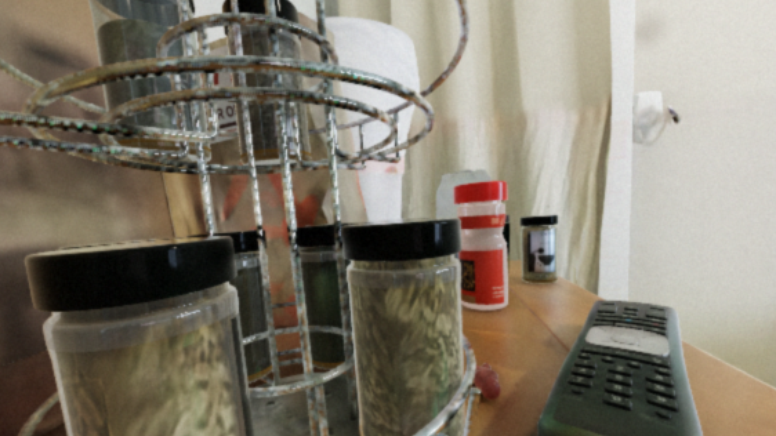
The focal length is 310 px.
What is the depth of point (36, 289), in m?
0.066
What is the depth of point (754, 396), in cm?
15.9
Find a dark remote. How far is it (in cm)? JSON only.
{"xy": [610, 391], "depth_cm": 13.0}
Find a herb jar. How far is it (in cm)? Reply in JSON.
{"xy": [541, 262], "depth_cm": 40.9}
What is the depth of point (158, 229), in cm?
25.4
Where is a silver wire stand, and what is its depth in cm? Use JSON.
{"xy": [305, 410], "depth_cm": 16.3}
